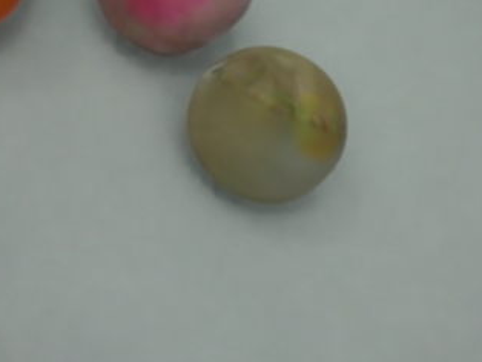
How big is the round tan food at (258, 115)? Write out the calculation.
Physical size: about 6.7 cm
Endpoints: (210, 67), (323, 180)
Size in pixels = sqrt((323 - 210)^2 + (180 - 67)^2) = 160 px
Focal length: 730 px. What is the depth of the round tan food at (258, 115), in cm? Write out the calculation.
Depth = focal length * physical size / size in pixels = 730 * 6.7 / 160 = 30.6 cm
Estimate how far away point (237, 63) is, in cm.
29.9
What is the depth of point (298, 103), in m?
0.292
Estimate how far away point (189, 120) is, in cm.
30.7
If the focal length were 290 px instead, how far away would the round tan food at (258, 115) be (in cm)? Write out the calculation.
Depth = focal length * physical size / size in pixels = 290 * 6.7 / 160 = 12.1 cm
